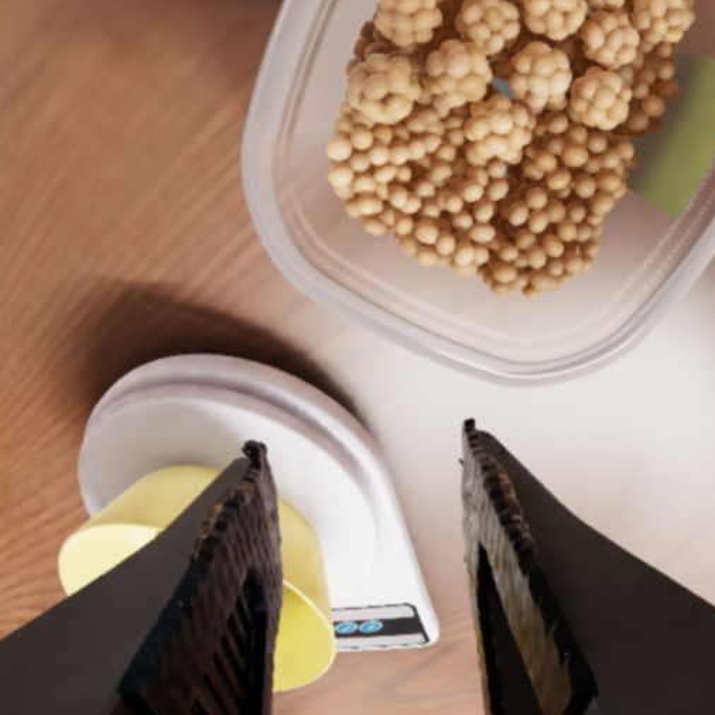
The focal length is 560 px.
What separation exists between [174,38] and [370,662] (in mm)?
384

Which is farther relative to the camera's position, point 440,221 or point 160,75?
point 160,75

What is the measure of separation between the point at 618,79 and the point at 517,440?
0.535ft

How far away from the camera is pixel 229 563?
66 mm

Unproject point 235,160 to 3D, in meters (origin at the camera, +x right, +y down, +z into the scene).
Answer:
(-0.046, -0.073, 0.196)

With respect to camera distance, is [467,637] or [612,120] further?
[467,637]

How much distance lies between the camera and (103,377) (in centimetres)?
25.4

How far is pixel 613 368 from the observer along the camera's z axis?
0.223 metres

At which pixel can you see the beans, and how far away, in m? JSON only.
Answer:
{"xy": [376, 185], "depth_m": 0.158}

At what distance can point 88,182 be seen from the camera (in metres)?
0.205

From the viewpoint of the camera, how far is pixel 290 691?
0.393 metres

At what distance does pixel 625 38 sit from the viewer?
12.4 cm

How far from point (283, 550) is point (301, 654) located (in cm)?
7.5

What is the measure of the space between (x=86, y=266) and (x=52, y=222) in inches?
1.00

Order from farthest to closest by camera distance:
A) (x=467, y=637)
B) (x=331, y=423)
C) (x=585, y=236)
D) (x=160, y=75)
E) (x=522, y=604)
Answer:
(x=467, y=637) → (x=331, y=423) → (x=160, y=75) → (x=585, y=236) → (x=522, y=604)

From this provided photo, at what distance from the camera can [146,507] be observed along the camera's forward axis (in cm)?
18.6

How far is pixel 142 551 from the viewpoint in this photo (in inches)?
2.51

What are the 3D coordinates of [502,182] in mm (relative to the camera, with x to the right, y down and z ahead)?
(43, -51, 155)
